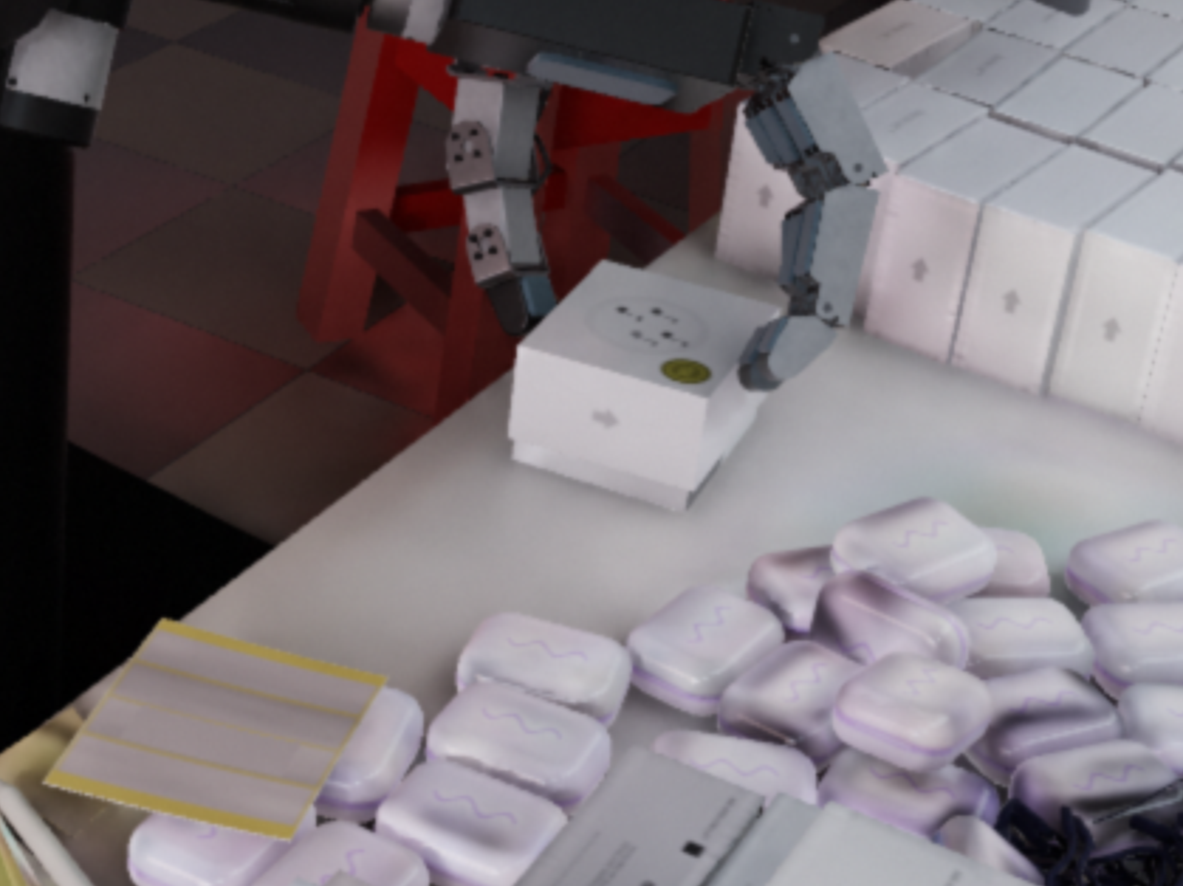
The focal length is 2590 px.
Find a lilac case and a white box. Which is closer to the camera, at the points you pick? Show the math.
Lilac case: at (924, 735), depth ≈ 92.3 cm
White box: at (599, 362), depth ≈ 111.3 cm
Comparison: 92.3 < 111.3
Answer: lilac case
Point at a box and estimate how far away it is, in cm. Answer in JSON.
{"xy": [602, 859], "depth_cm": 77.8}
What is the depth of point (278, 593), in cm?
103.9
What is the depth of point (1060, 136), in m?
1.318
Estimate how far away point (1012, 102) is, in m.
1.344
